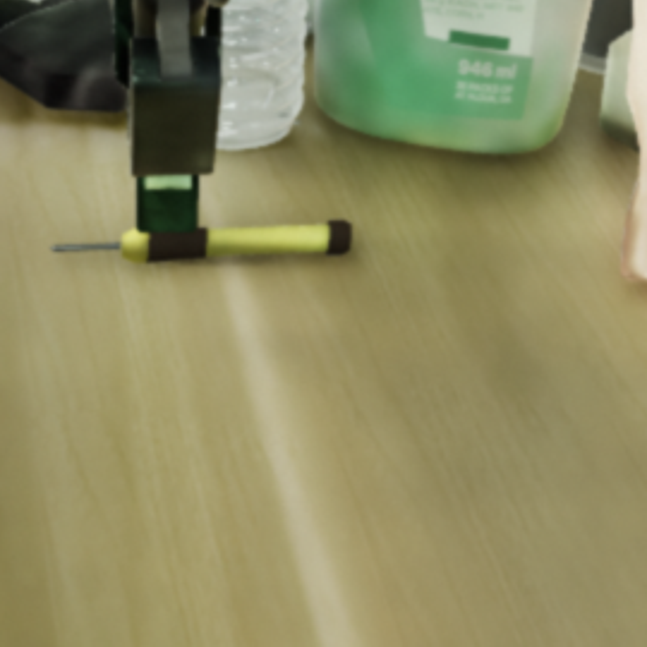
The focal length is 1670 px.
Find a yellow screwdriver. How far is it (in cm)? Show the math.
Location: (173, 243)
Edge pixels: (50, 249), (352, 237)
Apparent size = sqrt((352 - 50)**2 + (249 - 237)**2) = 302 px
True size ~ 11.5 cm
Distance = focal length * true size / apparent size = 1670 * 11.5 / 302 = 63.6 cm
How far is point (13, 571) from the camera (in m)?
0.517
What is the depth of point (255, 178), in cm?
69.8
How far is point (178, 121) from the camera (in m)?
0.519
